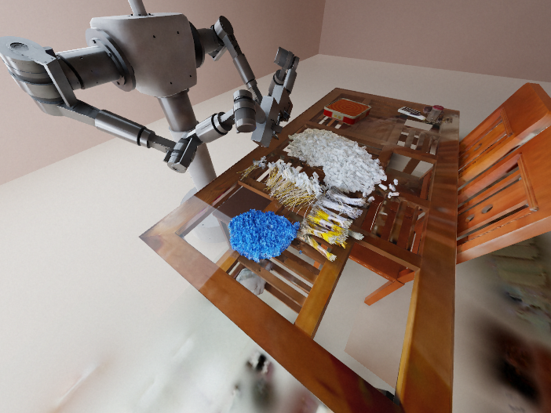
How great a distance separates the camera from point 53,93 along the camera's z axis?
522 millimetres

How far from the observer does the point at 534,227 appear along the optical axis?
1.496 ft

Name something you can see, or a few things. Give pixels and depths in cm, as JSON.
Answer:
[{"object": "dining chair", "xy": [542, 182], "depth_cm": 48.9}]

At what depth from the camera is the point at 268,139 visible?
72.7cm

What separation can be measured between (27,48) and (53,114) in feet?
0.572

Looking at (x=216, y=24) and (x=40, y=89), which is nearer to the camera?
(x=40, y=89)

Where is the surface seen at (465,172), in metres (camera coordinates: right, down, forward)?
(0.888, -0.164, 0.845)

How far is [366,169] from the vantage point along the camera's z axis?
846mm

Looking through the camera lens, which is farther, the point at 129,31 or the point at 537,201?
the point at 129,31

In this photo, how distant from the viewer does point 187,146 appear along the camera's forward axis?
0.661 meters

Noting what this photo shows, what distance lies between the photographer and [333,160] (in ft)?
2.892

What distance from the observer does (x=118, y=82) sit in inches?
26.25

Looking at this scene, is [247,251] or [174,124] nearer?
[247,251]

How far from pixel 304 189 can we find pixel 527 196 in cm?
63.8

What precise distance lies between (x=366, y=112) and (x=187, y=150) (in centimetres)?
115.5

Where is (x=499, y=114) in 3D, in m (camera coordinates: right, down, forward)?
(1.115, -0.459, 0.902)

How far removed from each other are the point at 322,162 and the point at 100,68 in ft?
2.877

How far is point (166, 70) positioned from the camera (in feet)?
2.333
